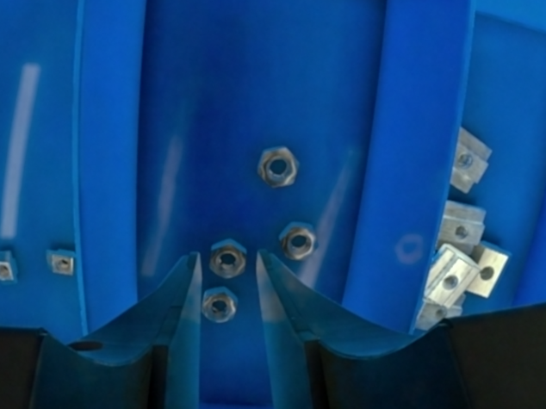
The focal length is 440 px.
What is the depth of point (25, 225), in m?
0.154
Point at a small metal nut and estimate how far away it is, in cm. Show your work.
Pixel: (240, 250)
Opposite edges: (225, 278), (230, 238)
Apparent size = √((230 − 225)² + (278 − 238)²) = 40 px
Real size ≈ 1.5 cm
Distance from the camera = focal length × real size / apparent size = 440 × 1.5 / 40 = 16.5 cm
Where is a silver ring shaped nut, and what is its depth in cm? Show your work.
Pixel: (308, 250)
Opposite edges: (292, 222), (304, 259)
Apparent size = √((304 − 292)² + (259 − 222)²) = 39 px
Real size ≈ 1.4 cm
Distance from the camera = focal length × real size / apparent size = 440 × 1.4 / 39 = 15.8 cm
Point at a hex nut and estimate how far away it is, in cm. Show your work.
Pixel: (269, 157)
Opposite edges: (263, 151), (293, 182)
Apparent size = √((293 − 263)² + (182 − 151)²) = 43 px
Real size ≈ 1.4 cm
Distance from the camera = focal length × real size / apparent size = 440 × 1.4 / 43 = 14.3 cm
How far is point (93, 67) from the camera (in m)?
0.092
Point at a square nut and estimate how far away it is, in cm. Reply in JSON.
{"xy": [450, 269], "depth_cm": 14.6}
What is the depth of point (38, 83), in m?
0.139
